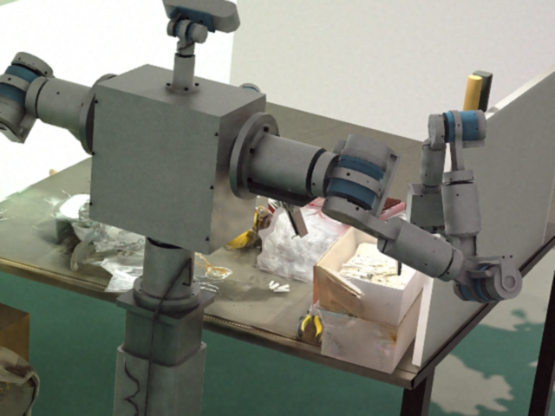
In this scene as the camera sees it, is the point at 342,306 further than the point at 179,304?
Yes

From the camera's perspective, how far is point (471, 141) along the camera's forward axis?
9.648 feet

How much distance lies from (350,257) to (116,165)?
2.533ft

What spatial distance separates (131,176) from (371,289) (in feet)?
2.04

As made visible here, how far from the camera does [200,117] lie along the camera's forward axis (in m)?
2.76

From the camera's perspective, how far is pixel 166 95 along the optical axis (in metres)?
2.82

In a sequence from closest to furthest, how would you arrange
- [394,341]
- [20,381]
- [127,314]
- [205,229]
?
[205,229], [127,314], [394,341], [20,381]

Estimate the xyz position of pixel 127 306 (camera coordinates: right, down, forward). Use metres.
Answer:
(-0.295, 0.194, 2.991)

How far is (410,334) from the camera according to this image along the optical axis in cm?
337.4

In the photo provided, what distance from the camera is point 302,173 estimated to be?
9.022ft

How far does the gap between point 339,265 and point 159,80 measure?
0.71 meters

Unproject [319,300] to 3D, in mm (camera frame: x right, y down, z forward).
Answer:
(91, 199, 3273)

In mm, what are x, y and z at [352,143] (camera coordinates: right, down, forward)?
(136, -117, 2742)

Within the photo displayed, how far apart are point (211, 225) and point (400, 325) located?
59.7 centimetres

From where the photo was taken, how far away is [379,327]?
3224 mm

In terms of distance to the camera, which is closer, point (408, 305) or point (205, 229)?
point (205, 229)

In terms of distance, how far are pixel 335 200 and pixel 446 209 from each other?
0.996 ft

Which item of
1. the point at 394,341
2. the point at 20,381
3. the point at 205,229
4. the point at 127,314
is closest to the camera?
the point at 205,229

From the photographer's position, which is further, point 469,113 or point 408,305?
point 408,305

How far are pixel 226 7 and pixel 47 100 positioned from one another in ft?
1.38

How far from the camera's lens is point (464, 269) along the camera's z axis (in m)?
2.85

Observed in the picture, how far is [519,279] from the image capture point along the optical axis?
2830 mm

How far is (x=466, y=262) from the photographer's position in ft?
9.36
